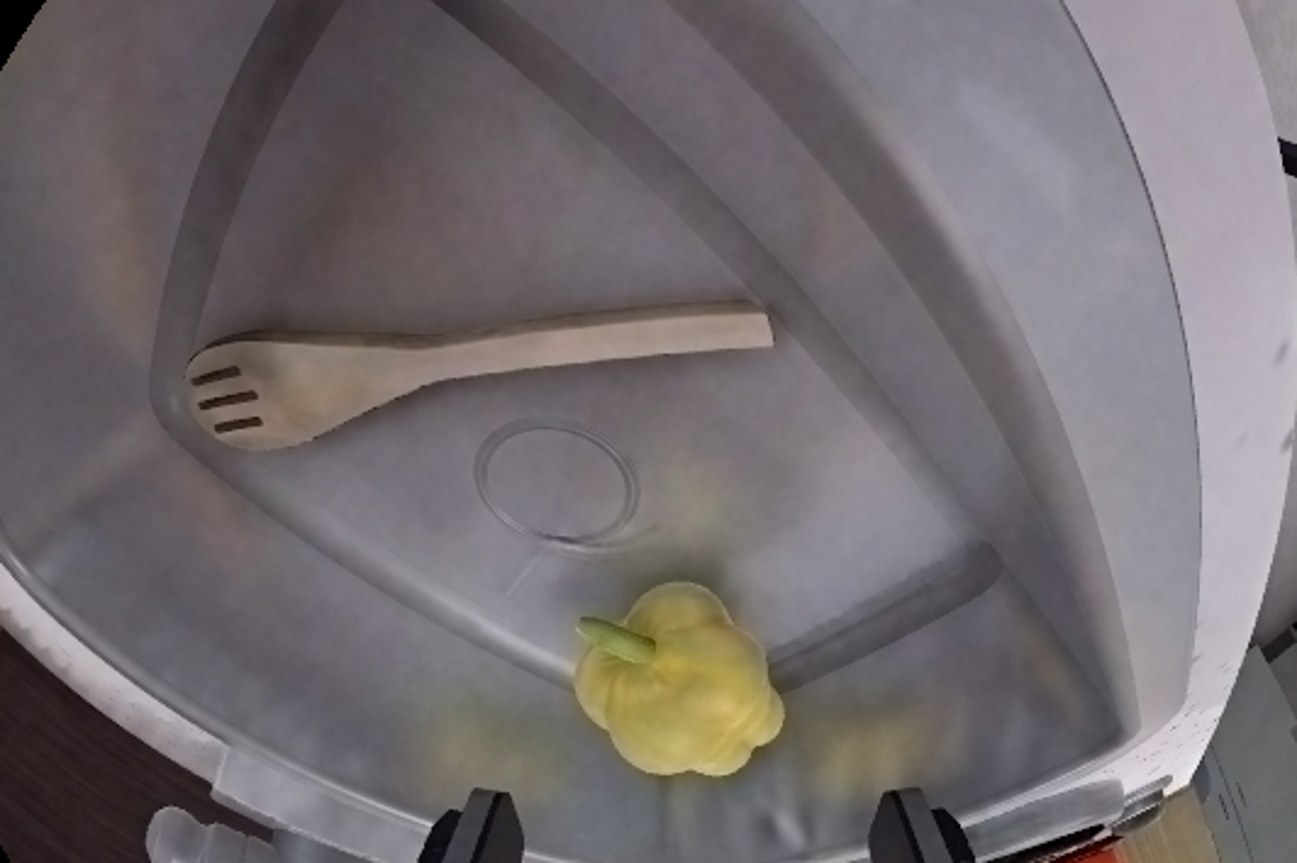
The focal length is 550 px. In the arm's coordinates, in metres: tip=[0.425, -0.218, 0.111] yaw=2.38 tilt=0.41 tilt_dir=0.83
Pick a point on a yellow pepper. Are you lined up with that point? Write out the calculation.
Yellow pepper: at (632, 669)
Where the gripper would land: (695, 741)
Gap right in the picture: about -0.015 m
Gap up in the picture: about 0.002 m
Picture right, in the arm's axes = (cos(yaw), sin(yaw)) = (cos(2.38), sin(2.38)) = (-0.724, 0.690)
Picture up, in the arm's axes = (-sin(yaw), cos(yaw)) = (-0.690, -0.724)
Move = gap right * picture right + gap up * picture up = -0.015 * (-0.724, 0.690) + 0.002 * (-0.690, -0.724) = (0.009, -0.012) m
Goal = tip + move = (0.425, -0.218) + (0.009, -0.012) = (0.434, -0.230) m
Length of the move = sqrt(0.009^2 + (-0.012)^2) = 0.015 m
Lined up (within 0.02 m)? 0.015 < 0.02, so yes
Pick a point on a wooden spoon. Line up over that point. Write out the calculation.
Wooden spoon: at (340, 374)
Where the gripper would land: (695, 741)
Gap right in the picture: about -0.075 m
Gap up in the picture: about 0.071 m
Picture right, in the arm's axes = (cos(yaw), sin(yaw)) = (cos(2.38), sin(2.38)) = (-0.724, 0.690)
Picture up, in the arm's axes = (-sin(yaw), cos(yaw)) = (-0.690, -0.724)
Move = gap right * picture right + gap up * picture up = -0.075 * (-0.724, 0.690) + 0.071 * (-0.690, -0.724) = (0.005, -0.103) m
Goal = tip + move = (0.425, -0.218) + (0.005, -0.103) = (0.430, -0.321) m
Length of the move = sqrt(0.005^2 + (-0.103)^2) = 0.103 m
Lined up before moving (within 0.02 m)? 0.103 >= 0.02, so no
